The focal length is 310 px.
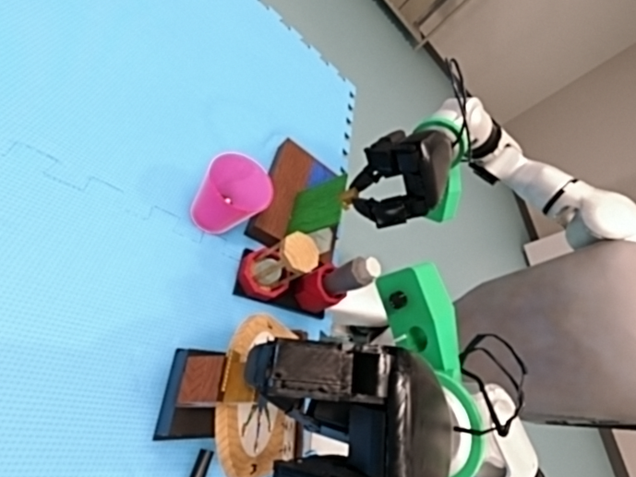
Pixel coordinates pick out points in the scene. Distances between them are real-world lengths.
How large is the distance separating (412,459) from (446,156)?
29.3 centimetres

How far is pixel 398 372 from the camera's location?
0.150 metres

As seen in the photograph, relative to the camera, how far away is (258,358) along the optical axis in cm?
17.8

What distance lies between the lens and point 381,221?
1.131 feet

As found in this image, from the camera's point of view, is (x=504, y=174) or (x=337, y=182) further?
(x=504, y=174)

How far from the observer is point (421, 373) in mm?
161

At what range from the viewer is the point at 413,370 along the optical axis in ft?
0.508

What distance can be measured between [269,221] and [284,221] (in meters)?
0.025

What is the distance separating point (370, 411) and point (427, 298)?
11.5cm

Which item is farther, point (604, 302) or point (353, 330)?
point (353, 330)

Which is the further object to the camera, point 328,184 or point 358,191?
point 328,184

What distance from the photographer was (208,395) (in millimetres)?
198

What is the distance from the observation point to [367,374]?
15.4 centimetres

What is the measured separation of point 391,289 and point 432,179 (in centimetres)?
12.7

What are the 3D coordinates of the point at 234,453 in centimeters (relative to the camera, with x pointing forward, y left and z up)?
(21.8, 5.4, -14.3)

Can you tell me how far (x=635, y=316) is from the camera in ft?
0.994

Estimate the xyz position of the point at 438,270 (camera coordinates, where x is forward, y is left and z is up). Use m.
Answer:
(1.489, -0.615, -0.159)
